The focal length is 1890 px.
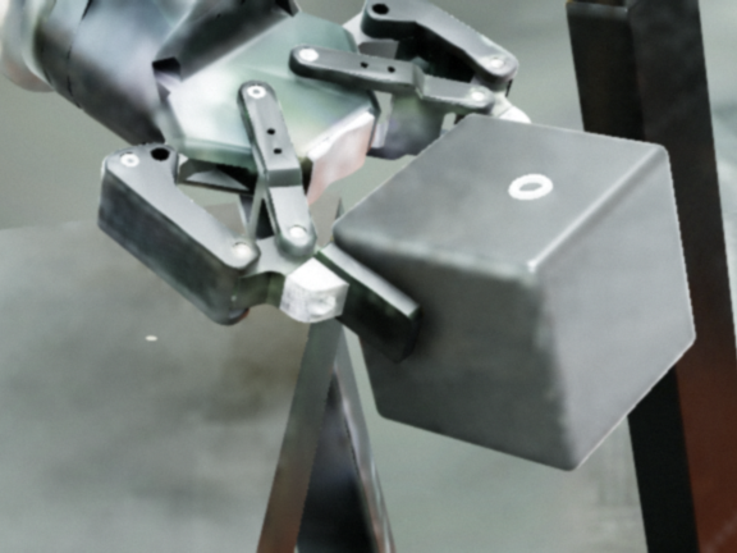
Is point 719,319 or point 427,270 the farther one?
point 719,319

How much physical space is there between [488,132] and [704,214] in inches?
24.88

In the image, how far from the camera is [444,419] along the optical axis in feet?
1.889

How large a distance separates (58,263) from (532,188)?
0.870 feet

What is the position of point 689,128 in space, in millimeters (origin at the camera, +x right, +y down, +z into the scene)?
(197, -91, 1162)

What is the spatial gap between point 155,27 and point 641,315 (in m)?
0.175

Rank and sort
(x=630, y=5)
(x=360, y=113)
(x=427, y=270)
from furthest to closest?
(x=630, y=5), (x=360, y=113), (x=427, y=270)

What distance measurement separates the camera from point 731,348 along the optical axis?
1270mm

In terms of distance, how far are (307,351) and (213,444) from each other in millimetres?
63

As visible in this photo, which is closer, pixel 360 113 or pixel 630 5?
pixel 360 113

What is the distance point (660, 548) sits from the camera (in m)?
1.313

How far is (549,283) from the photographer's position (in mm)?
527

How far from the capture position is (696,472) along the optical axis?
1.264 m

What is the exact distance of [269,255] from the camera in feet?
1.842

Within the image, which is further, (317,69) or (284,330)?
(284,330)

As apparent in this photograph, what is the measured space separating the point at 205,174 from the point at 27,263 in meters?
0.189

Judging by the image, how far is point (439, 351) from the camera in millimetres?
561

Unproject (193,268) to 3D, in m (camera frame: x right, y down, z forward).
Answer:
(-0.052, -0.002, 0.560)

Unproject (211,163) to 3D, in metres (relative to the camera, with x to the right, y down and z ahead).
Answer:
(-0.049, -0.036, 0.596)

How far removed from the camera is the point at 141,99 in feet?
1.954

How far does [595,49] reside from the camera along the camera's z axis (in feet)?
3.625

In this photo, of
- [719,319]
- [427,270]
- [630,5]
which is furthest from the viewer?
[719,319]

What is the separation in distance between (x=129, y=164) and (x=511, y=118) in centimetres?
13.1
